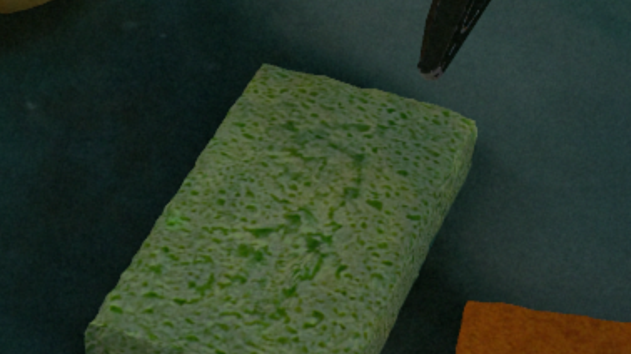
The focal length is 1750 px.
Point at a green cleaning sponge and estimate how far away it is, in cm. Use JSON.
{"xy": [341, 189], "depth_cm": 47.7}
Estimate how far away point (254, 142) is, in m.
0.49
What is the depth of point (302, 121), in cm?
49.8
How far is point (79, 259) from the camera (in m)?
0.48
